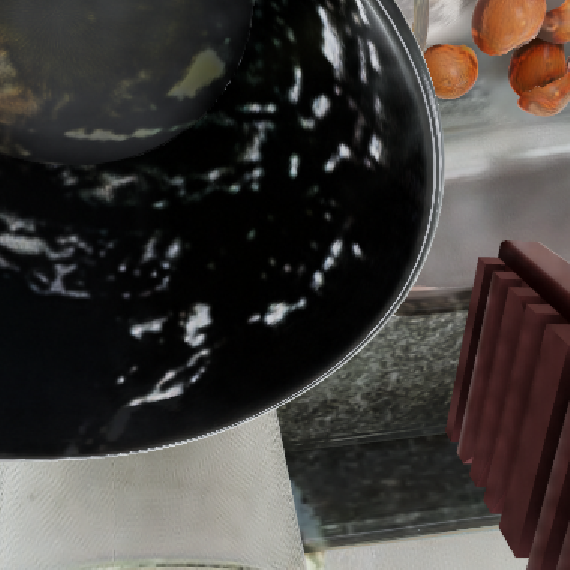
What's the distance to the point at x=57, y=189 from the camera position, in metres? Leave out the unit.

0.356

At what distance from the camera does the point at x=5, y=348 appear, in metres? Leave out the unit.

0.314

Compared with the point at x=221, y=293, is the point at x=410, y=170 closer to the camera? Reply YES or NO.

YES

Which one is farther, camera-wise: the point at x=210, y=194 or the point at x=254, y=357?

point at x=210, y=194

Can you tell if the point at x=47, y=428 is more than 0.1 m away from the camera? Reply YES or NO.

YES

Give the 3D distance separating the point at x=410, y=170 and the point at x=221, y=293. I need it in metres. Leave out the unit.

0.117

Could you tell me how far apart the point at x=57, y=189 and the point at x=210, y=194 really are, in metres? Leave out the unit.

0.072

